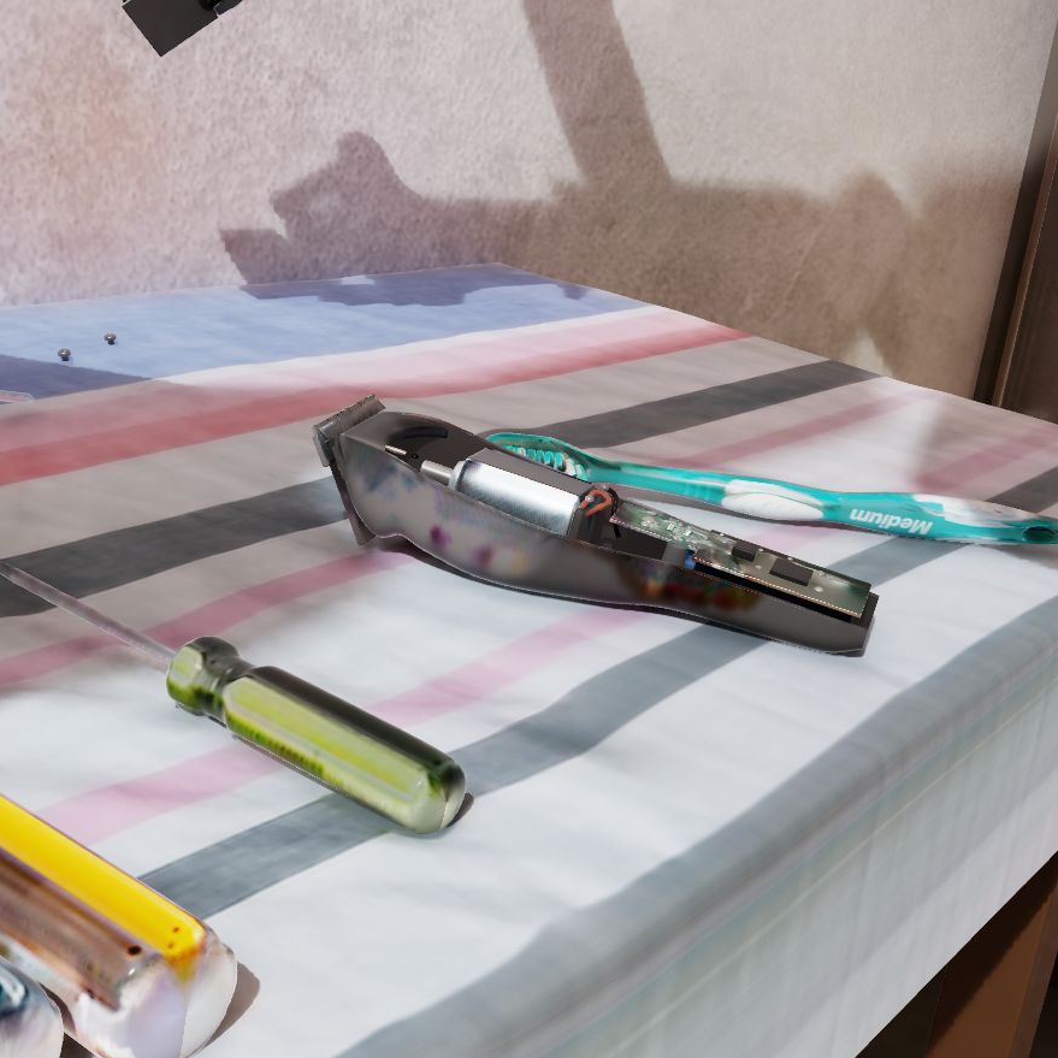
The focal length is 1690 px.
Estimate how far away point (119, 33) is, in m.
0.60
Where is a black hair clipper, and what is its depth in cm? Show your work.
Location: (379, 479)
Endpoints: (316, 450), (844, 651)
Apparent size = √((844 - 316)² + (651 - 450)²) = 565 px
Physical size ≈ 14.1 cm
Distance from the camera = focal length × physical size / apparent size = 1690 × 14.1 / 565 = 42.2 cm
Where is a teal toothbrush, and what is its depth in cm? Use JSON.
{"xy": [918, 519], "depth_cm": 51.2}
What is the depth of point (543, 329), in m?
0.70
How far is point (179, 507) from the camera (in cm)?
44.1
